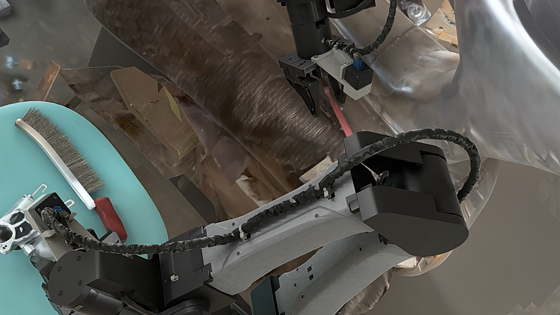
Input: depth of the brown rectangular bar at (53, 70)
Use metres. Roughly is fine. Tell me briefly.
Output: In camera coordinates, the brown rectangular bar at (53, 70) has a depth of 1.6 m.
Input: depth of the long red bar at (334, 105)
Use metres. Roughly is fine. Tell me briefly.
Output: In camera coordinates, the long red bar at (334, 105) has a depth of 1.5 m.
Input: depth of the spot at (6, 146)
Use metres. Roughly is fine. Tell me briefly.
Output: In camera coordinates, the spot at (6, 146) has a depth of 1.3 m.
Input: depth of the brush at (39, 136)
Use metres. Roughly is fine. Tell me briefly.
Output: In camera coordinates, the brush at (39, 136) has a depth of 1.3 m.
Input: depth of the spot at (290, 205)
Use metres. Roughly is fine. Tell me briefly.
Output: In camera coordinates, the spot at (290, 205) has a depth of 0.9 m.
